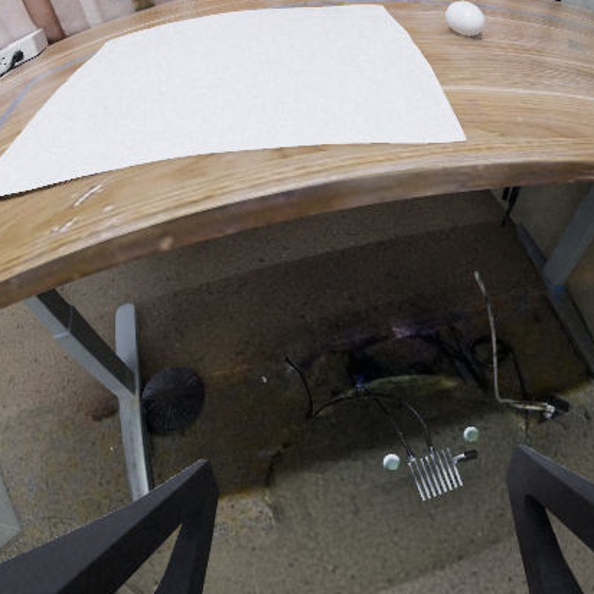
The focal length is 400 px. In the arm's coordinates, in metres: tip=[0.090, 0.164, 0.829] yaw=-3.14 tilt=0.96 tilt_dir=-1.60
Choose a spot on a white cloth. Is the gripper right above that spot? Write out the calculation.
White cloth: pixel (294, 77)
Going straight down, the gripper lands at: (343, 544)
Error right in the image ≈ -0.046 m
Error up in the image ≈ 0.321 m
Image right, in the arm's axes = (cos(yaw), sin(yaw)) = (cos(-3.14), sin(-3.14)) = (-1.000, -0.002)
Image up, in the arm's axes = (-sin(yaw), cos(yaw)) = (0.002, -1.000)
Move = error right · image right + error up · image up = -0.046 · (-1.000, -0.002) + 0.321 · (0.002, -1.000) = (0.047, -0.321) m
Goal = tip + move = (0.090, 0.164) + (0.047, -0.321) = (0.137, -0.157) m
Distance to move = √(0.047² + (-0.321)²) = 0.324 m
Lined up (within 0.02 m)? 0.324 ≥ 0.02, so no
